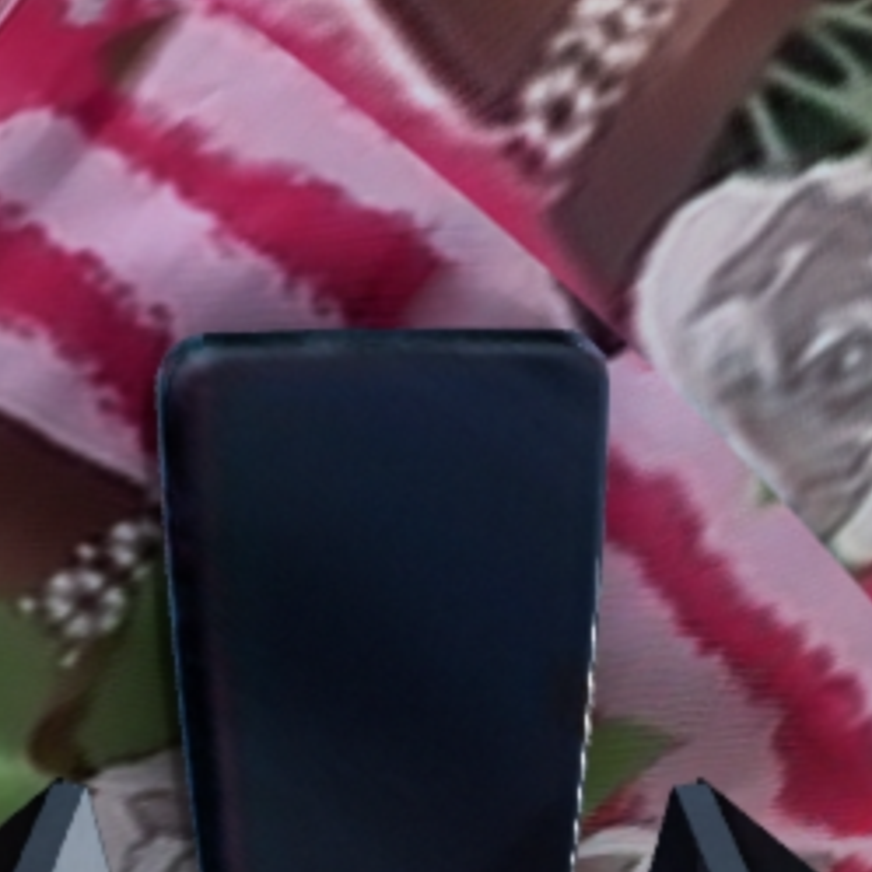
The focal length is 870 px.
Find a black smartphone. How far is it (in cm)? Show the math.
Position in the image: (436, 614)
Edge pixels: (178, 686), (595, 686)
Size in the image = 595 - 178 = 417 px
Actual size ≈ 7.7 cm
Depth = focal length * actual size / size in the image = 870 * 7.7 / 417 = 16.1 cm
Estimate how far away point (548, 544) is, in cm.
14.9
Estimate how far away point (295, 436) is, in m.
0.145
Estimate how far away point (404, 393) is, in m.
0.143
